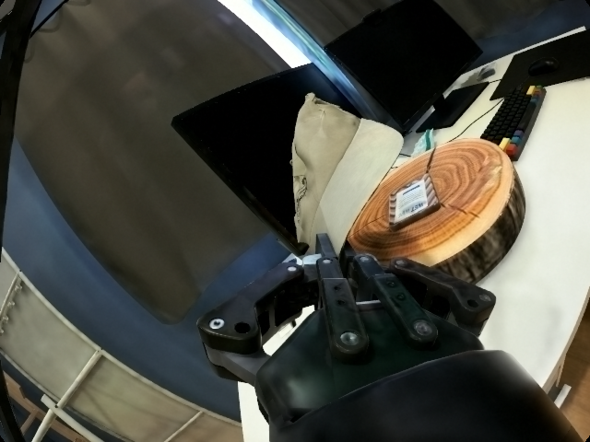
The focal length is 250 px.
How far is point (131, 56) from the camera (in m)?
0.576
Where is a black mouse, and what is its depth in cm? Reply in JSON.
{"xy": [534, 69], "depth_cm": 36.9}
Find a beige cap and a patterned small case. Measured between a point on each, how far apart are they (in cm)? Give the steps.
Beige cap: at (348, 177), depth ~ 16.6 cm
Patterned small case: at (423, 213), depth ~ 30.5 cm
Gap in the image plane ~ 13.6 cm
Depth gap = 30.5 - 16.6 = 13.9 cm
Straight-line distance = sqrt(gap in the image plane**2 + depth gap**2) = sqrt(13.6**2 + 13.9**2) = 19.4 cm
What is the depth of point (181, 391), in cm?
77.0
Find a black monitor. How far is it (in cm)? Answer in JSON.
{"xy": [395, 42], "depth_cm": 60.3}
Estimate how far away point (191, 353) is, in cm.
77.2
